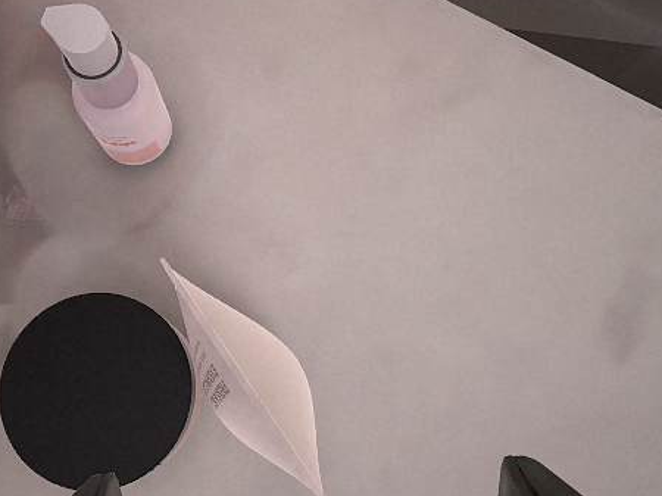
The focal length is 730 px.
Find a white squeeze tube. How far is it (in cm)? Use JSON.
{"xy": [267, 399], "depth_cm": 19.1}
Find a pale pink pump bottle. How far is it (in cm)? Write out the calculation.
Location: (139, 125)
Edge pixels: (83, 119), (154, 81)
Apparent size = sqrt((154 - 83)^2 + (119 - 81)^2) = 81 px
Actual size ≈ 3.6 cm
Depth = focal length * actual size / apparent size = 730 * 3.6 / 81 = 32.4 cm
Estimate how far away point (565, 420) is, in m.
0.335
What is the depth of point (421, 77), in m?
0.373
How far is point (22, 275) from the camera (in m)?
0.361
